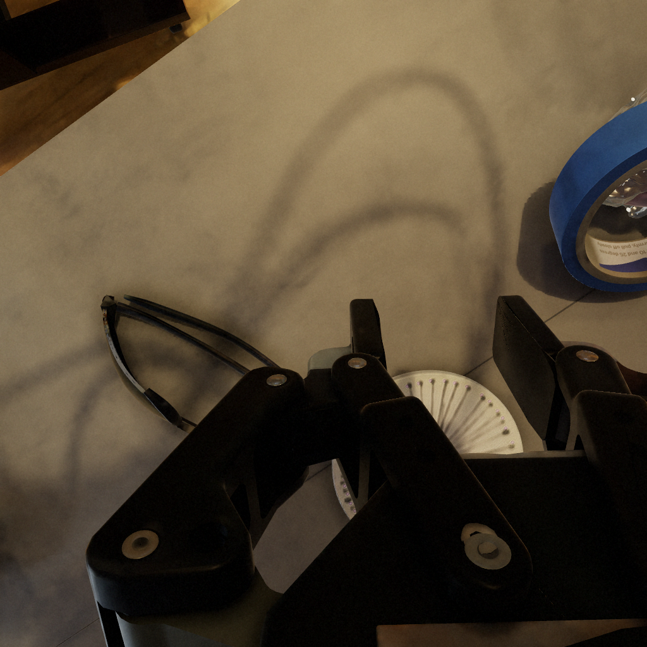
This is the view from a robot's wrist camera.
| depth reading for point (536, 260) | 29.2cm |
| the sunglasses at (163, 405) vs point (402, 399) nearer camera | Point (402, 399) |
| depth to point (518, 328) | 14.7cm |
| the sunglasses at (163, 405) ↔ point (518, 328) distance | 17.3cm |
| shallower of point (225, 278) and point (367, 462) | Point (367, 462) |
